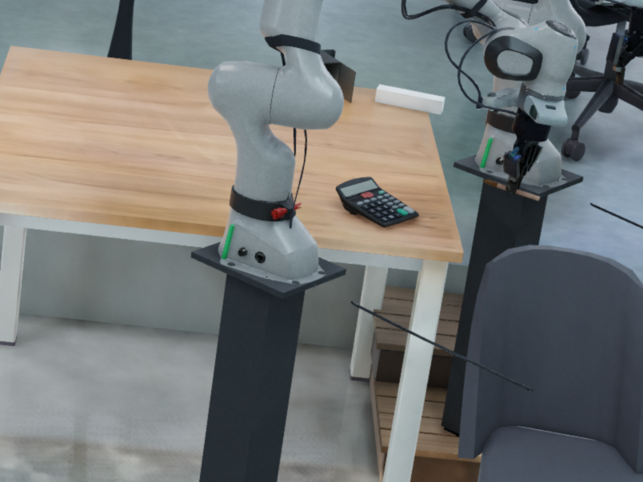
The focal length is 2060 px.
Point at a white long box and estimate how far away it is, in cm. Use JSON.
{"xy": [404, 99], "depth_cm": 499.8}
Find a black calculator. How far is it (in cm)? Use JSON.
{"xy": [370, 200], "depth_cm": 430.4}
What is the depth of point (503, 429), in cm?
408.5
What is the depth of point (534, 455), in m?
4.002
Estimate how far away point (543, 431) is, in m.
4.108
